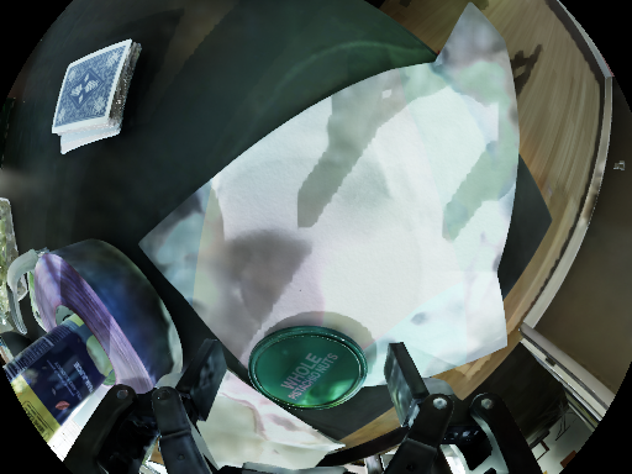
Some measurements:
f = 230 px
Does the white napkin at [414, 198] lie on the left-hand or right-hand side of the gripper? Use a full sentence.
The white napkin at [414, 198] lies to the gripper's right.
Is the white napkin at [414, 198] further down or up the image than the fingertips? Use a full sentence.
The white napkin at [414, 198] is further up in the image.
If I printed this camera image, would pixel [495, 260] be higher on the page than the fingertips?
Yes.
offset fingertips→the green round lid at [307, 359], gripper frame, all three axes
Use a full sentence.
The arm brings its fingertips to the green round lid at [307, 359] by translating the gripper 1mm to the right, 31mm down and 22mm forward.
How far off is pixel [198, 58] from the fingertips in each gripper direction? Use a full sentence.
Expressed in the hand's own frame, the displacement to pixel [198, 58] is 70mm to the left, 171mm up and 29mm forward.
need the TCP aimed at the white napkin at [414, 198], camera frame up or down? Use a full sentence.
For pointing at the white napkin at [414, 198], the required shift in the wrist image is up.
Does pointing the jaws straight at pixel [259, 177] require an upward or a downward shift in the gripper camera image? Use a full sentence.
In my own camera frame, to point at pixel [259, 177] I have to go up.
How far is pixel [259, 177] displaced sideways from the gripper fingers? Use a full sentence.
Measured sideways from the fingers, the position of pixel [259, 177] is 25mm to the left.
